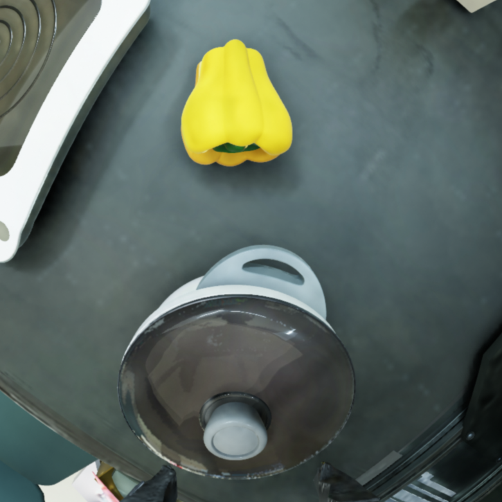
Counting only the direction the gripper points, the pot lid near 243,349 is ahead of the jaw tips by 0.034 m.
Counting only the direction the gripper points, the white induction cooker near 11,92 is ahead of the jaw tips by 0.067 m.
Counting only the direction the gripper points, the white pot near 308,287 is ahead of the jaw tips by 0.054 m.
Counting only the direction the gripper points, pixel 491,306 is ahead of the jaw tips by 0.104 m.
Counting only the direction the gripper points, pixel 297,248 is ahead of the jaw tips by 0.102 m.
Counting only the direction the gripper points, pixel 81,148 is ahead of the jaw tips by 0.101 m.
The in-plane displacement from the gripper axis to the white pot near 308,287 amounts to 0.028 m right and 0.054 m up.
